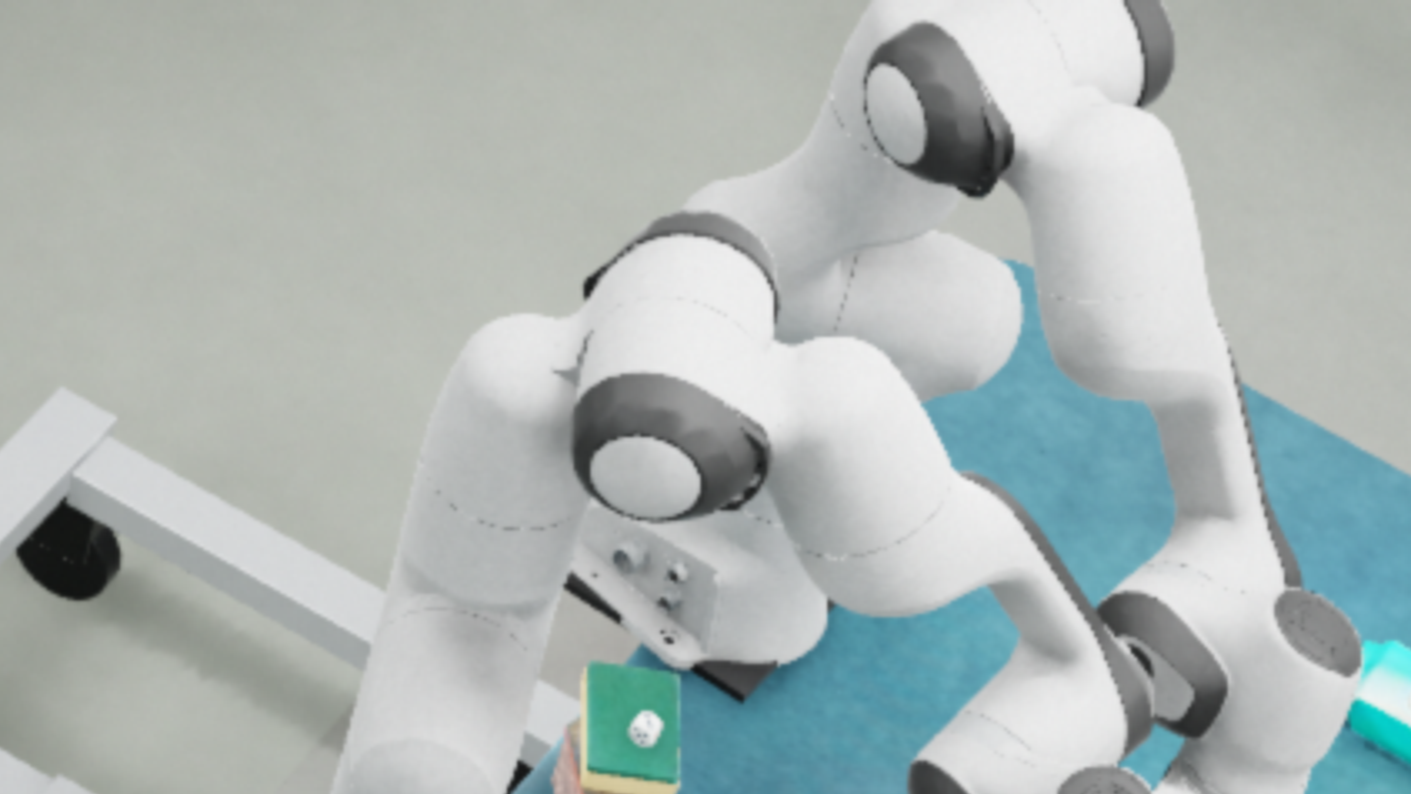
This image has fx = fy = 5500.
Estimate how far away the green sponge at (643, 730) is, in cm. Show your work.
True size ≈ 7.2 cm
Edge pixels: (580, 730), (679, 730)
Size in pixels = 679 - 580 = 99 px
Distance from the camera = focal length * true size / size in pixels = 5500 * 7.2 / 99 = 400.0 cm
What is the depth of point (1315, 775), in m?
4.179
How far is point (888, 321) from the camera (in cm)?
385.7
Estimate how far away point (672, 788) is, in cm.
389.2
